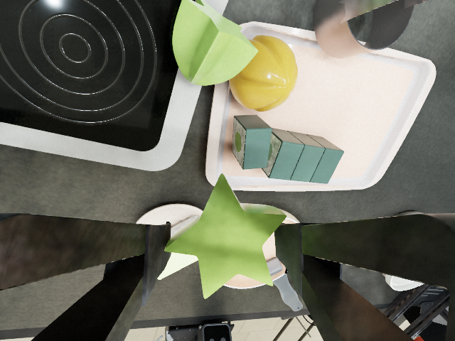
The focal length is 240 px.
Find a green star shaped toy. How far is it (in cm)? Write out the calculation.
Pixel: (221, 247)
Edge pixels: (201, 286), (265, 205)
Size in the image = √((265 - 201)² + (286 - 205)²) = 103 px
Actual size ≈ 4.0 cm
Depth = focal length · actual size / size in the image = 240 · 4.0 / 103 = 9.3 cm
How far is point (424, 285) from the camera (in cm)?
47.9
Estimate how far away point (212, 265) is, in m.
0.090
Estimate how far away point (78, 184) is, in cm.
21.1
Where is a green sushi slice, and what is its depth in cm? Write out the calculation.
Pixel: (325, 172)
Edge pixels: (324, 138), (327, 183)
Size in the image = √((327 - 324)² + (183 - 138)²) = 45 px
Actual size ≈ 4.4 cm
Depth = focal length · actual size / size in the image = 240 · 4.4 / 45 = 23.5 cm
